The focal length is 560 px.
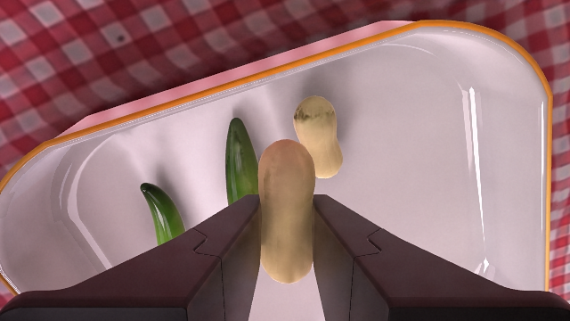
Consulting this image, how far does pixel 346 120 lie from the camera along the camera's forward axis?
22.1cm

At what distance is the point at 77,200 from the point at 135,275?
14.6cm

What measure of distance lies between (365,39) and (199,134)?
78 millimetres

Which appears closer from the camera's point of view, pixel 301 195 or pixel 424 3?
pixel 301 195

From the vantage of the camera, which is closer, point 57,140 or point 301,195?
point 301,195

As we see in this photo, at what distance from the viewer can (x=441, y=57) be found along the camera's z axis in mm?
210

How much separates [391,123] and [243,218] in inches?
4.60

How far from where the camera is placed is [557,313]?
0.08 m

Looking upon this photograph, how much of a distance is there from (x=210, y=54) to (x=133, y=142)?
0.04 meters

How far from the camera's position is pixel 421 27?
0.552 ft

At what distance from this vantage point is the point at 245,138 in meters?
0.21

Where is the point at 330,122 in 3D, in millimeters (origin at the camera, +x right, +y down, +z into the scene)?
(17, -14, 203)

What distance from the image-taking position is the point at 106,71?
0.652 feet

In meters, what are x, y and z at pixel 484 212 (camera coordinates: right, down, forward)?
(0.092, 0.024, 0.258)

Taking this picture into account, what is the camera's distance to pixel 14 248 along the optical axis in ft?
0.66

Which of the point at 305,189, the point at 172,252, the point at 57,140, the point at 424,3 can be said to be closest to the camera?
the point at 172,252

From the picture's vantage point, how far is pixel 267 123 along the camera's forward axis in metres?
0.22
